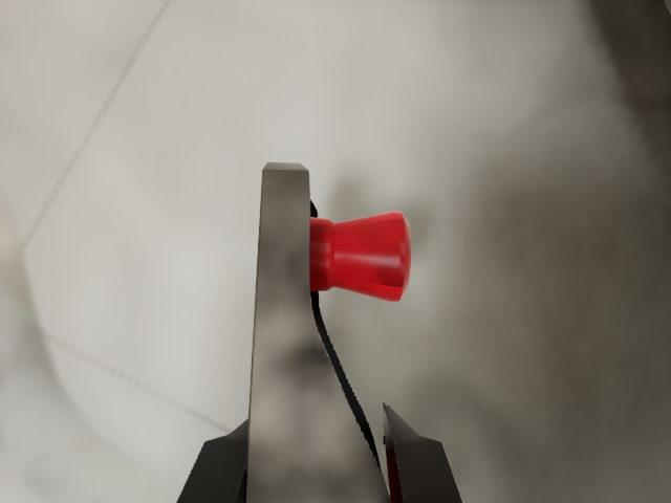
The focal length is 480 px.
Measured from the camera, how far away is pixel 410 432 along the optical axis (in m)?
0.130

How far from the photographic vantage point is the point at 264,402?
0.371ft

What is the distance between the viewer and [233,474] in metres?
0.110

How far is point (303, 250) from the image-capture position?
4.69 inches

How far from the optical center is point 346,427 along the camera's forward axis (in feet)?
0.368

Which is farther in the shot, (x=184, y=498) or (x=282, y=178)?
(x=282, y=178)

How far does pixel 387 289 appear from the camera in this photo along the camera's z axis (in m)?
0.136

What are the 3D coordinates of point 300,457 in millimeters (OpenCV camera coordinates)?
(-8, 48, 111)

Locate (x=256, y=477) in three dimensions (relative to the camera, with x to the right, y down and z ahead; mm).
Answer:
(-18, 52, 111)

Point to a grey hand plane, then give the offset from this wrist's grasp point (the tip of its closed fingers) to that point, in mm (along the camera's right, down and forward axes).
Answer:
(297, 370), offset (-6, -24, -44)

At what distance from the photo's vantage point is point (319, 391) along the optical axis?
0.372 ft

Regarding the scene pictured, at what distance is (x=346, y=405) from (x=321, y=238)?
0.046 m

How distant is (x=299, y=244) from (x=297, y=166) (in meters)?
0.022

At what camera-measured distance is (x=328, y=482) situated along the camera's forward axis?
111 mm

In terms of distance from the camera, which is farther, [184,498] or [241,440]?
[241,440]

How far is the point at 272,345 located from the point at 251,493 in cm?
3.4
